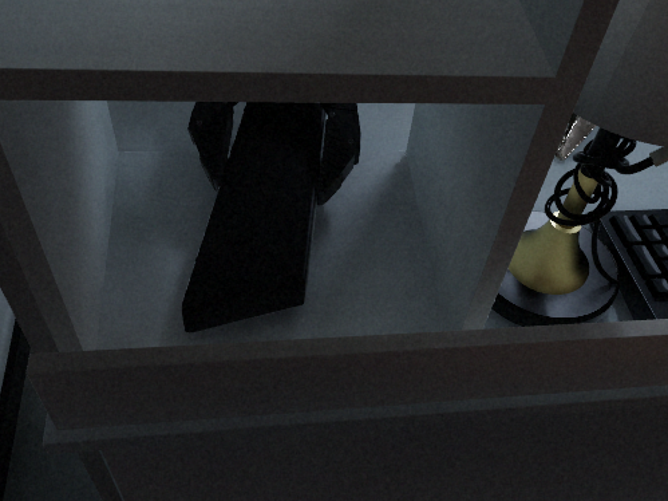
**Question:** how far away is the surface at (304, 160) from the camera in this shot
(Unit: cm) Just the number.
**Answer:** 57.9

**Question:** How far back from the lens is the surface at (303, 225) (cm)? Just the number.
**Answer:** 53.2

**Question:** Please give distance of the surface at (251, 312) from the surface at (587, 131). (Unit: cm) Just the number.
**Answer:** 42.1

